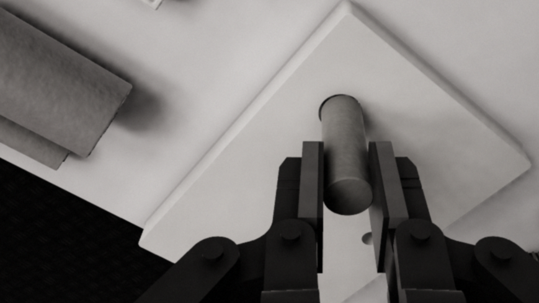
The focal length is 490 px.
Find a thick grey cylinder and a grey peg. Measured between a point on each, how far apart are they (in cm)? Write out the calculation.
Thick grey cylinder: pixel (54, 90), depth ≈ 16.5 cm
Grey peg: pixel (344, 185), depth ≈ 14.5 cm
Gap in the image plane ≈ 10.1 cm
Depth gap = 16.5 - 14.5 = 2.0 cm
Straight-line distance = √(gap in the image plane² + depth gap²) = √(10.1² + 2.0²) = 10.3 cm
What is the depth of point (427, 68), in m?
0.188
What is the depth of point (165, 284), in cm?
10.8
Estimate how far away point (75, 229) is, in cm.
25.3
